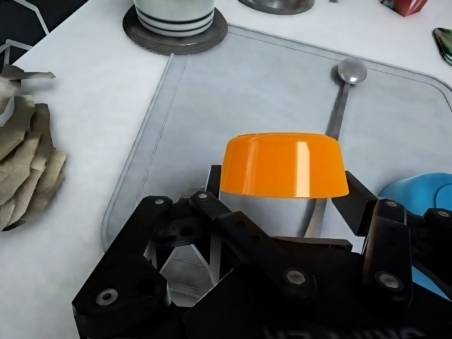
| TCP aim correction toward the plant saucer at x=216, y=37 | left by 4.9 centimeters and up by 9.4 centimeters |
| the spoon at x=351, y=69 vertical alignment error from the gripper's centerline, hand camera | up by 5.5 centimeters |
| the spoon at x=351, y=69 lateral side relative to the gripper | right |
| camera-to-plant saucer at x=216, y=37 distance | 34.9 centimeters |
| end effector approach distance the spoon at x=351, y=69 | 19.9 centimeters |
